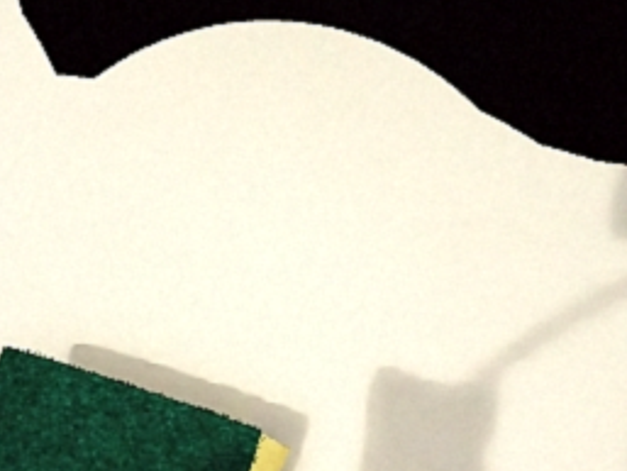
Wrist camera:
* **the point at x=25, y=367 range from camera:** 0.26 m
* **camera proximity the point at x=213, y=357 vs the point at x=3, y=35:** the point at x=213, y=357
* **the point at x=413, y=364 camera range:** 0.29 m
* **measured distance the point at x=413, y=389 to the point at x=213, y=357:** 0.05 m
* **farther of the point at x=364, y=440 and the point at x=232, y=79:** the point at x=232, y=79
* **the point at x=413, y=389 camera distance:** 0.29 m
